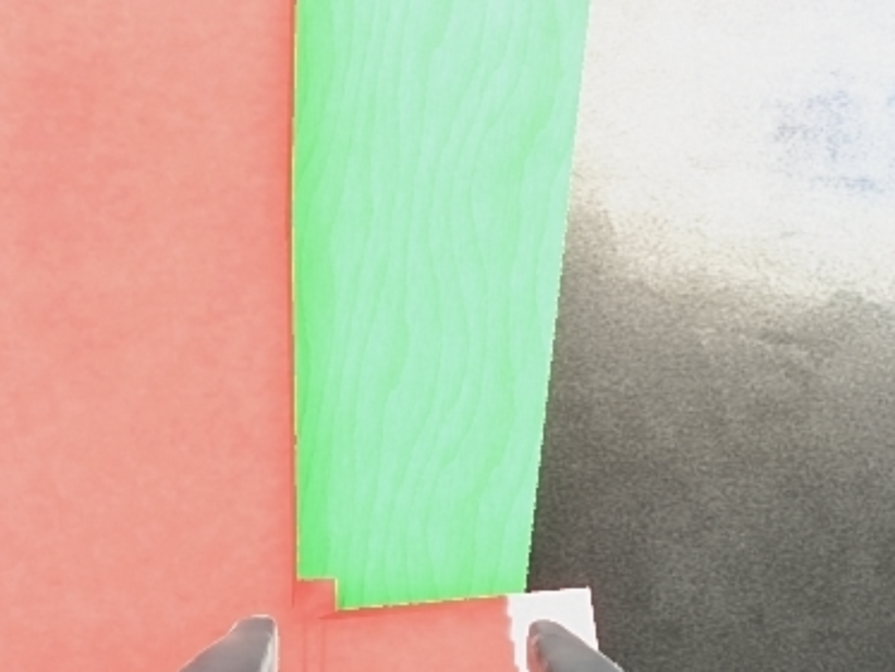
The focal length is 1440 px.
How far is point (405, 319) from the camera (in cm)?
27.0
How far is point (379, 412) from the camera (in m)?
0.271
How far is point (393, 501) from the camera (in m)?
0.273
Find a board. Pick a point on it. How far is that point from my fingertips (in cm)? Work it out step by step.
Where the fingertips would meet: pixel (399, 661), depth ≈ 21.2 cm
Board: pixel (388, 422), depth ≈ 27.2 cm
Ahead = object depth - fingertip depth = 27.2 - 21.2 = 6.0 cm
Right of the fingertips ≈ -0.1 cm
Down from the fingertips ≈ -3.2 cm
Distance = √(ahead² + right² + down²) = √(6.0² + (-0.1)² + (-3.2)²) = 6.8 cm
